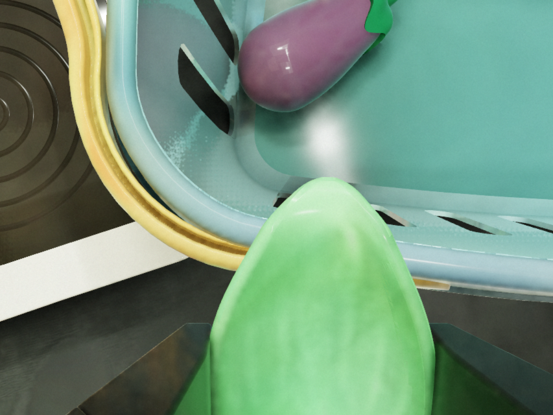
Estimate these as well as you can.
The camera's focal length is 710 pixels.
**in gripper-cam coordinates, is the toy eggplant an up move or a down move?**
Up

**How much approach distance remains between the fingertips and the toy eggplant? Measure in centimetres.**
About 18.0 cm

